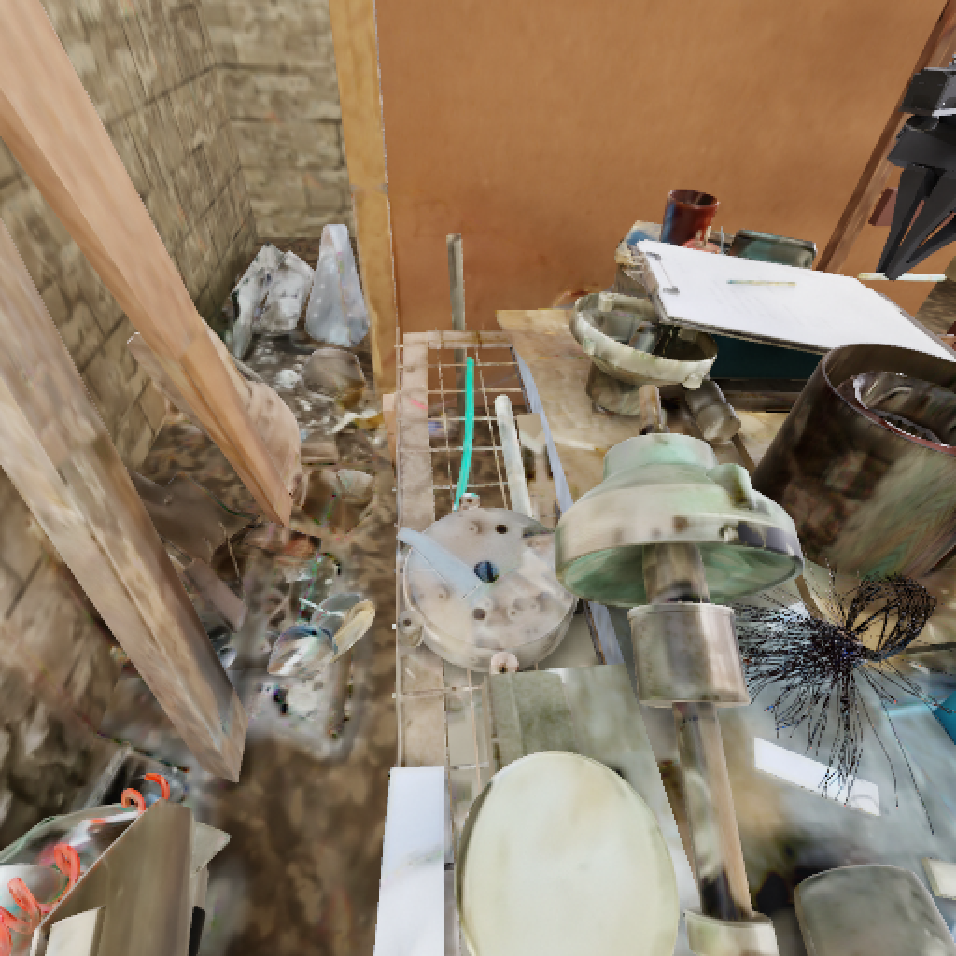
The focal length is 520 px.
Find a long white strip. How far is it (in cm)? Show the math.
Location: (424, 900)
Edges: (383, 860), (443, 860)
Apparent span = 443 - 383 = 60 px
Real span ≈ 3.7 cm
Depth = focal length · real span / apparent span = 520 · 3.7 / 60 = 32.1 cm
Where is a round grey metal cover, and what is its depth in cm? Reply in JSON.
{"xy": [518, 620], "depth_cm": 40.4}
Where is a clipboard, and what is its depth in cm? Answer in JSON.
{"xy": [781, 318], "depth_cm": 54.7}
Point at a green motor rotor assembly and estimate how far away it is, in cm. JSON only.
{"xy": [665, 490], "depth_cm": 30.0}
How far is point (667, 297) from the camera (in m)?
0.538
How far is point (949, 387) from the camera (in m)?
0.435
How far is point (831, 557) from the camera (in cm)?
42.3
